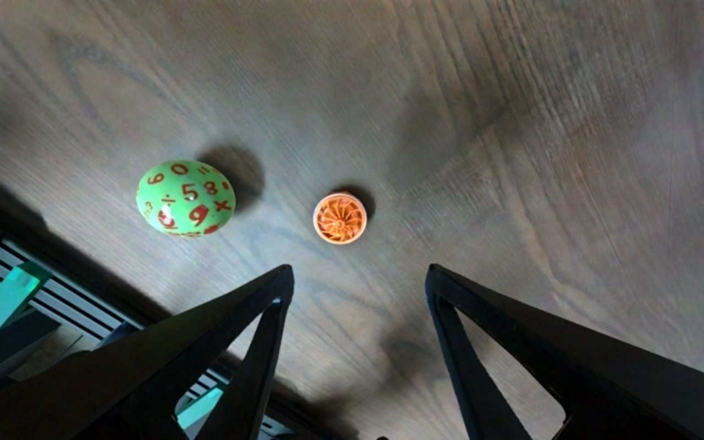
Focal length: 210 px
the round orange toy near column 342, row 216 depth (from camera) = 19.0 centimetres
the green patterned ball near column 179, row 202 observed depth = 14.8 centimetres
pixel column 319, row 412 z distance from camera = 32.4 centimetres
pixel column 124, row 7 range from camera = 16.1 centimetres
